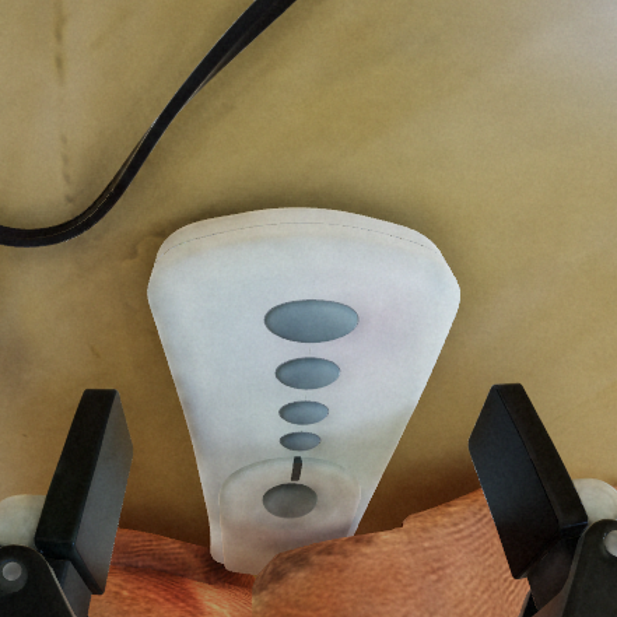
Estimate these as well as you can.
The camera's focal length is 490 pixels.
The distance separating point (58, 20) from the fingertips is 9.6 cm.
